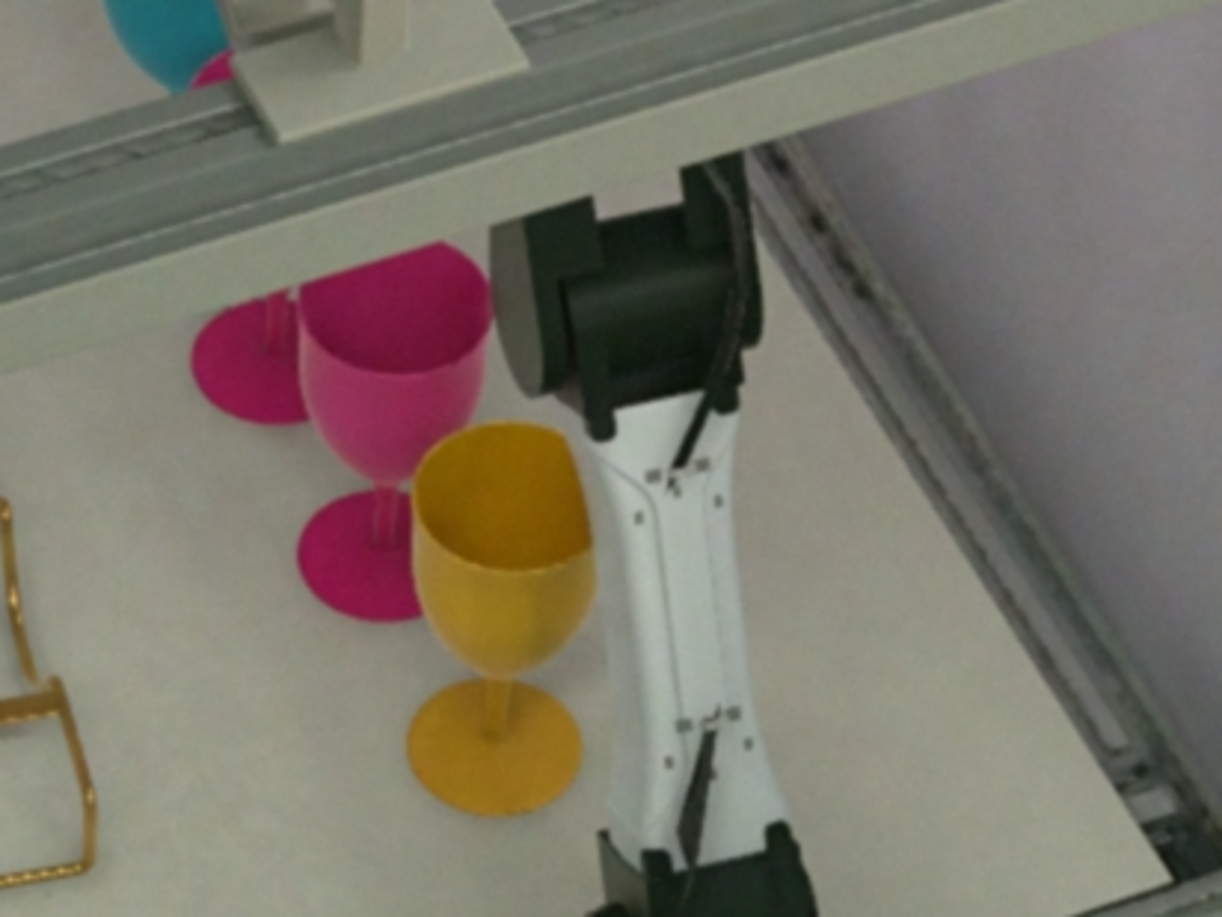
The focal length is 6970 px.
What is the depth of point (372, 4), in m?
1.87
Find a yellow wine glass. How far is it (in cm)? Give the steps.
Position in the image: (502, 538)
Edge pixels: (424, 616), (583, 620)
Size in the image = √((583 - 424)² + (620 - 616)²) = 159 px
Physical size ≈ 6.6 cm
Depth = focal length × physical size / size in the image = 6970 × 6.6 / 159 = 289.3 cm
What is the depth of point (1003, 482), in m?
3.18
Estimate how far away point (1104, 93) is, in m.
2.96
